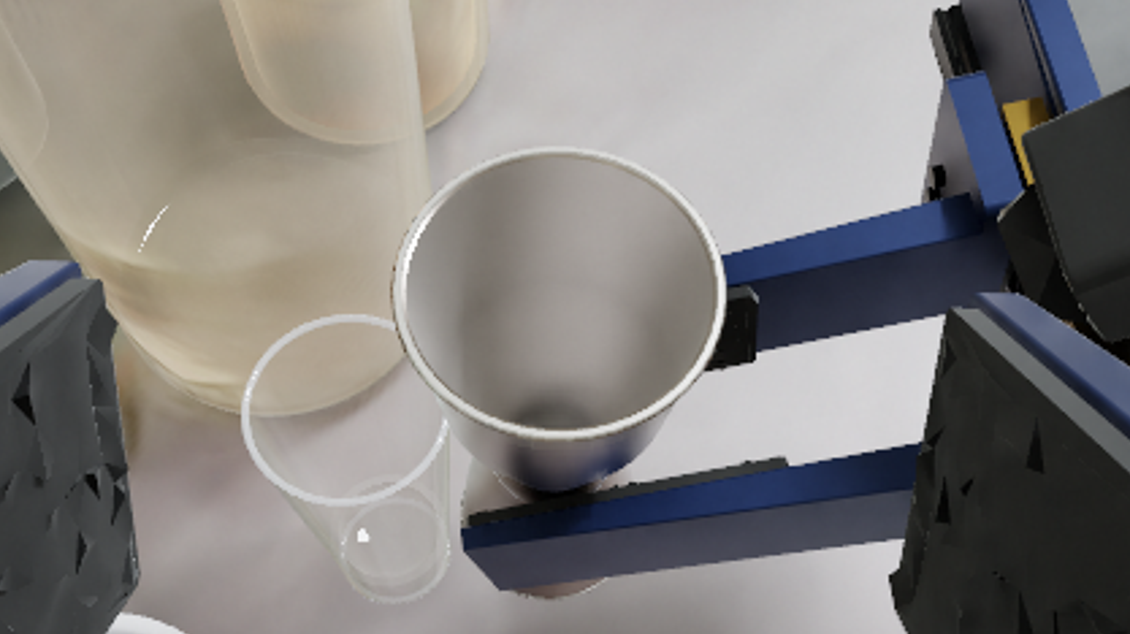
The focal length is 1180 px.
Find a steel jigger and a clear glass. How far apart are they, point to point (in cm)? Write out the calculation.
Steel jigger: pixel (513, 307), depth ≈ 18.3 cm
Clear glass: pixel (348, 486), depth ≈ 34.3 cm
Gap across the image ≈ 5.8 cm
Depth gap = 34.3 - 18.3 = 16.0 cm
Distance = √(gap across the image² + depth gap²) = √(5.8² + 16.0²) = 17.0 cm
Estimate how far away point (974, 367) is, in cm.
7.9
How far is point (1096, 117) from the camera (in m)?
0.14
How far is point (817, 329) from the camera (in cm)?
20.7
